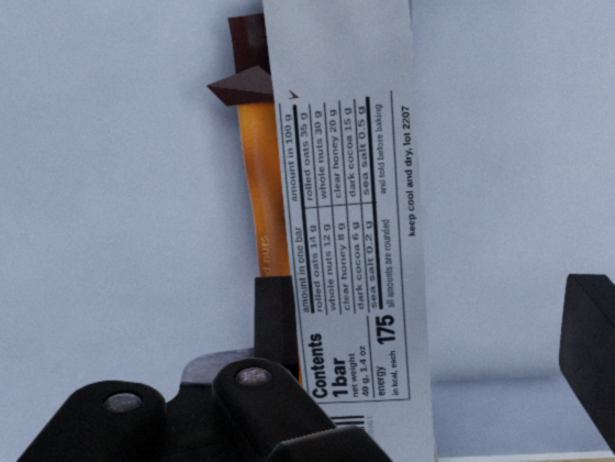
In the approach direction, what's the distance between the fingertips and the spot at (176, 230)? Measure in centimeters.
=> 4.7
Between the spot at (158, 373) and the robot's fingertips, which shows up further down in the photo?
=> the spot at (158, 373)
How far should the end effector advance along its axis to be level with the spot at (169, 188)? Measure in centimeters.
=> 4.6
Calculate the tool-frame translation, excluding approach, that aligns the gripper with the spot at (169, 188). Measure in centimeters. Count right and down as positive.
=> [-5.6, -1.2]
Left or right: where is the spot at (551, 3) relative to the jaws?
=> right
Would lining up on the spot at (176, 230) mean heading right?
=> nope
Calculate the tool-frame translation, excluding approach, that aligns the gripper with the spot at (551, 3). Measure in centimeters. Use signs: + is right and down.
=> [5.1, -5.4]
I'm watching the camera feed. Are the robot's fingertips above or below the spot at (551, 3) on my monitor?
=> below
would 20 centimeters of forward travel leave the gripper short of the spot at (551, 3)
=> nope
